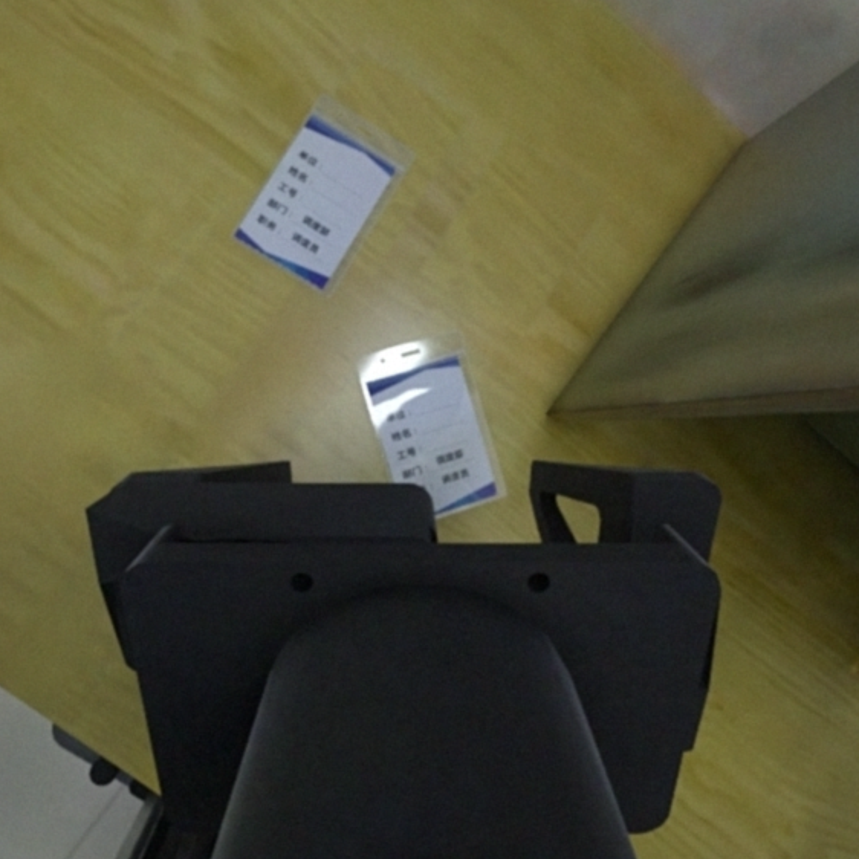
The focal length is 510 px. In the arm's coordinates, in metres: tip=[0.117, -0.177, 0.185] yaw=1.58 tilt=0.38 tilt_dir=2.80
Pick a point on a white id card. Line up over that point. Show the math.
White id card: at (447, 431)
Going straight down, the gripper lands at: (376, 457)
Gap right in the image ≈ 0.048 m
Gap up in the image ≈ 0.018 m
Image right, in the arm's axes = (cos(yaw), sin(yaw)) = (cos(1.58), sin(1.58)) = (-0.009, 1.000)
Image up, in the arm's axes = (-sin(yaw), cos(yaw)) = (-1.000, -0.009)
Move = gap right · image right + gap up · image up = 0.048 · (-0.009, 1.000) + 0.018 · (-1.000, -0.009) = (-0.018, 0.048) m
Goal = tip + move = (0.117, -0.177) + (-0.018, 0.048) = (0.099, -0.129) m
Distance to move = √((-0.018)² + 0.048²) = 0.051 m
Lined up before the move (within 0.02 m)? 0.051 ≥ 0.02, so no
